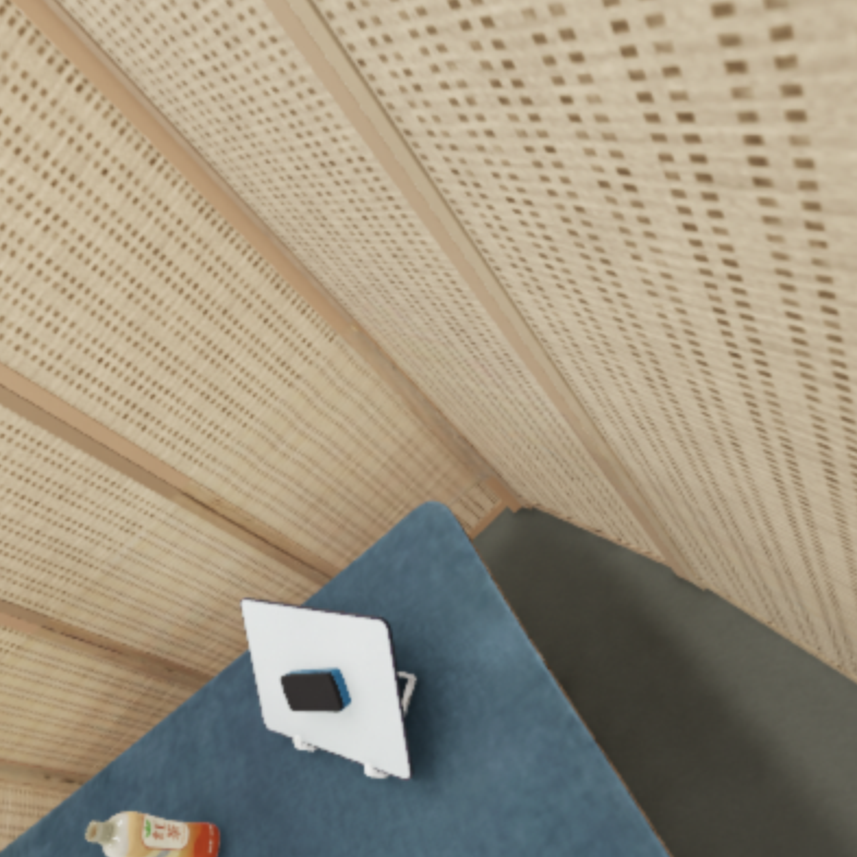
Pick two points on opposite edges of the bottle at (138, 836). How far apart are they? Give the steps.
Real size ~ 21.1 cm
Edge pixels: (87, 831), (219, 845)
Size in pixels = sqrt((219 - 87)**2 + (845 - 831)**2) = 133 px
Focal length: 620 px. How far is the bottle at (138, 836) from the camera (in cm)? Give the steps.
Distance = focal length * real size / size in pixels = 620 * 21.1 / 133 = 98.4 cm
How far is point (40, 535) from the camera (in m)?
1.299
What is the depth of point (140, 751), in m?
1.233
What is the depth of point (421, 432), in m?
1.501
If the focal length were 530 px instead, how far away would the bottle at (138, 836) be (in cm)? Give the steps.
Distance = focal length * real size / size in pixels = 530 * 21.1 / 133 = 84.1 cm
